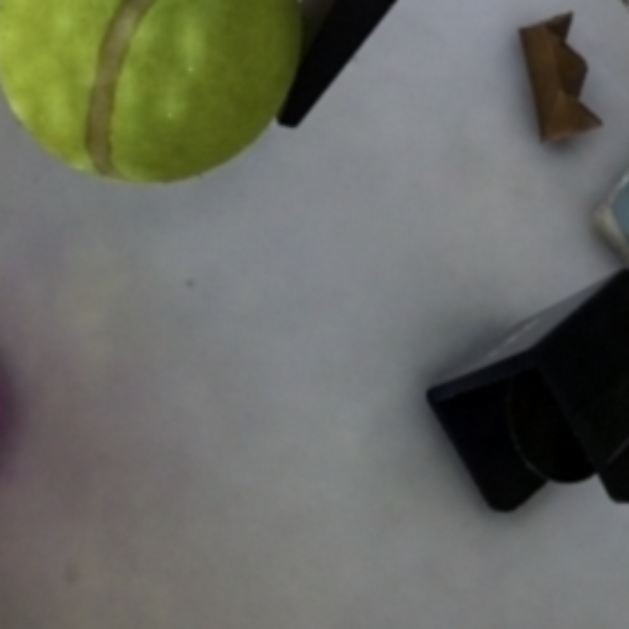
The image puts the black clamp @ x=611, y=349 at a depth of 0.172 meters.
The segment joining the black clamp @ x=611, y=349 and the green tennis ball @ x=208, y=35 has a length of 0.134 meters.
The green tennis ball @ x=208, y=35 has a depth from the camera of 0.099 meters.
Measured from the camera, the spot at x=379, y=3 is 0.117 meters away.
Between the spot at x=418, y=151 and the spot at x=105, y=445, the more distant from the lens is the spot at x=418, y=151.
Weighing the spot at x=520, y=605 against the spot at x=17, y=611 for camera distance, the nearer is the spot at x=17, y=611.
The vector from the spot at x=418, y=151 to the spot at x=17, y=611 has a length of 0.217 meters.
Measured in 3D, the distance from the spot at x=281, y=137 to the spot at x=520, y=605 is 0.193 meters.
